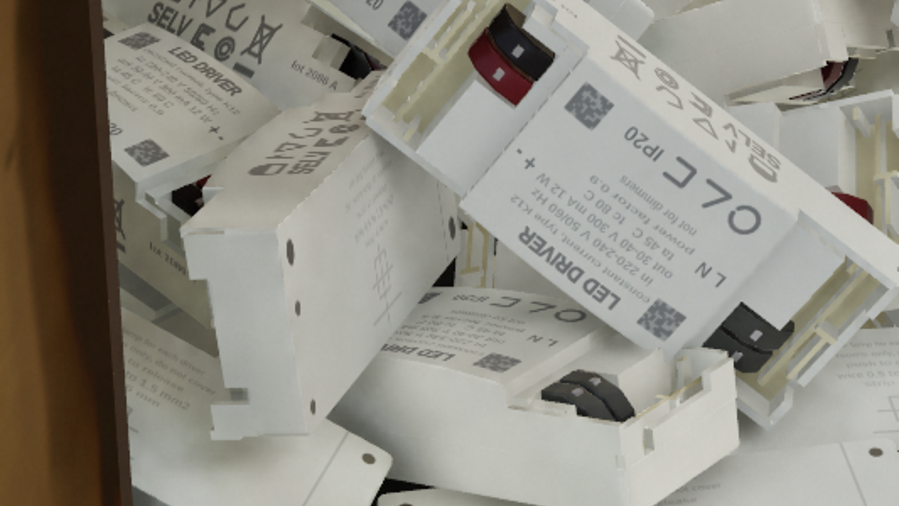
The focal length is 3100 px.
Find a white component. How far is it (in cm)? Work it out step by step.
Location: (768, 267)
Edges: (420, 27), (838, 351)
Apparent size = sqrt((838 - 420)^2 + (351 - 27)^2) = 529 px
Real size: about 9.3 cm
Depth = focal length * real size / apparent size = 3100 * 9.3 / 529 = 54.5 cm
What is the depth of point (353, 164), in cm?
53.2
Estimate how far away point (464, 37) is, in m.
0.536
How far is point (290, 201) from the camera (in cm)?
50.8
